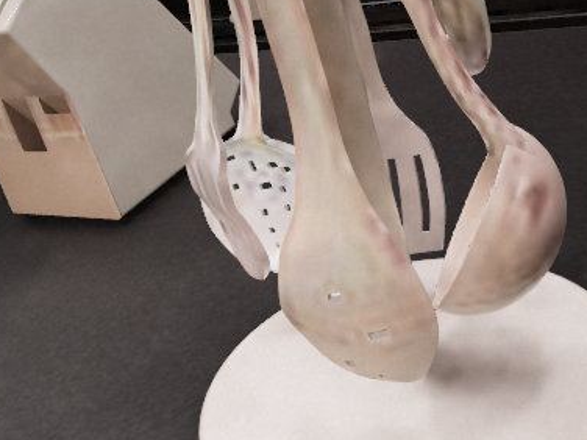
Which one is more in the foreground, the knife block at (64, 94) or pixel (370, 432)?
Pixel (370, 432)
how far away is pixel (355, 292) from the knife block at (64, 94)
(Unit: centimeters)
22.5 cm
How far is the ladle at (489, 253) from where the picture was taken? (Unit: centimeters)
23.3 cm
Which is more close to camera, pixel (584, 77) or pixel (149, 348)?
Pixel (149, 348)
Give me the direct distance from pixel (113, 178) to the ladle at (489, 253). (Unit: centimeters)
24.4 cm
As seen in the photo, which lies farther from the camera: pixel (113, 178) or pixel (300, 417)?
Pixel (113, 178)
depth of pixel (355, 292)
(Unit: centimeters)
23.7 cm
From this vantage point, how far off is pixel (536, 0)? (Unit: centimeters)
52.0 cm
